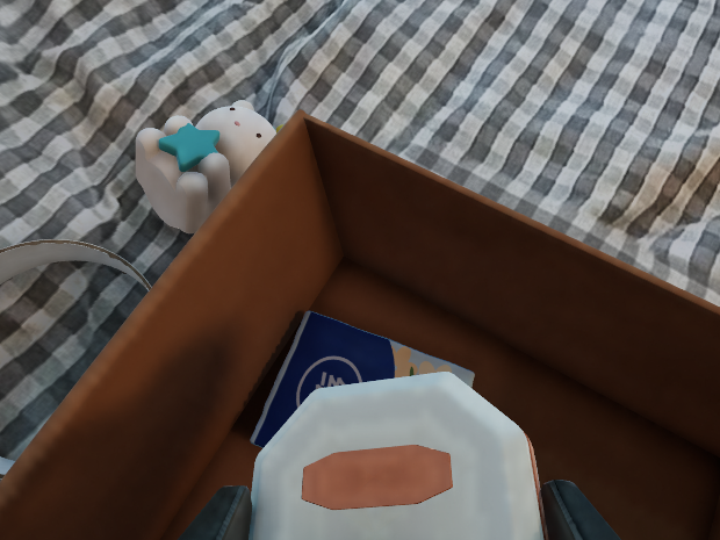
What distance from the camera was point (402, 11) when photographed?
30.3cm

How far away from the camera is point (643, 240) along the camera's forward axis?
25.2 cm

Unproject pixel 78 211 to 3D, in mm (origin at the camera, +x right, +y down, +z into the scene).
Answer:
(-131, -28, 257)

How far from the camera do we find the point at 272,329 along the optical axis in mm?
224

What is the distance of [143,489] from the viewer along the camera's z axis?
0.629ft

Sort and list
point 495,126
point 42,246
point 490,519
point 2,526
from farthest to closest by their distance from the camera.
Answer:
point 495,126
point 42,246
point 2,526
point 490,519

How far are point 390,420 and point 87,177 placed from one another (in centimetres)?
23.1

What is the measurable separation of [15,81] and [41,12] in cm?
4.4

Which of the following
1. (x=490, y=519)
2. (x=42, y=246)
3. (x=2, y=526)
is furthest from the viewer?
(x=42, y=246)

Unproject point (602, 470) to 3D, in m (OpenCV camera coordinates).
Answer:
(0.097, 0.079, 0.219)

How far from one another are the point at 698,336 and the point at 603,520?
86mm

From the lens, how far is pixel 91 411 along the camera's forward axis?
0.14 meters

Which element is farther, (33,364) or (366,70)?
(366,70)

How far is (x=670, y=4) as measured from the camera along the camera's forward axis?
30.3 centimetres

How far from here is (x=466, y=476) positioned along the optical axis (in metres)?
0.09

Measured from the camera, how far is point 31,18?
27.8 centimetres

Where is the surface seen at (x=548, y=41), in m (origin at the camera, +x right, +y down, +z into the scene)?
(0.111, -0.134, 0.297)

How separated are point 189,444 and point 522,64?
254 mm

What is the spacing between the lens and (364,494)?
3.66 inches

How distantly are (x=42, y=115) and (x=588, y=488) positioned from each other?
0.30 meters

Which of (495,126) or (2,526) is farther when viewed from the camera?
(495,126)

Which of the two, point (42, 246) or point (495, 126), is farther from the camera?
point (495, 126)
